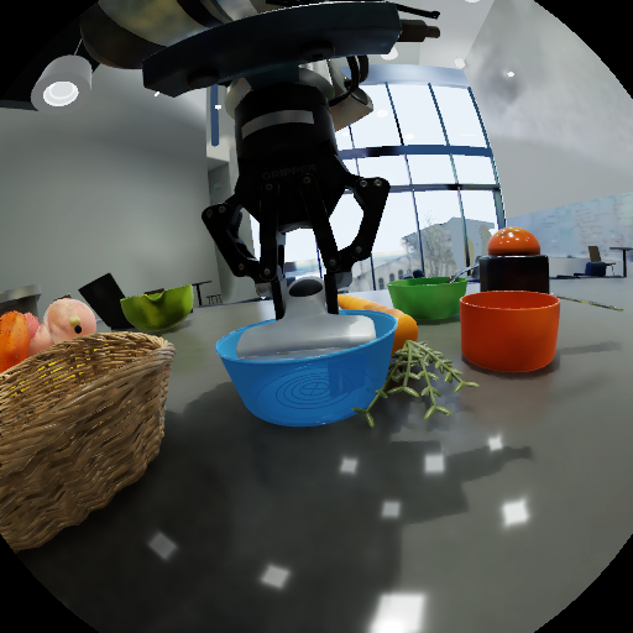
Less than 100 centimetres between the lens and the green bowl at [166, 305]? yes
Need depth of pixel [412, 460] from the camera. around 9.8 centimetres
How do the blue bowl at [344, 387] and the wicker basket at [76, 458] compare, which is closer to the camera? the wicker basket
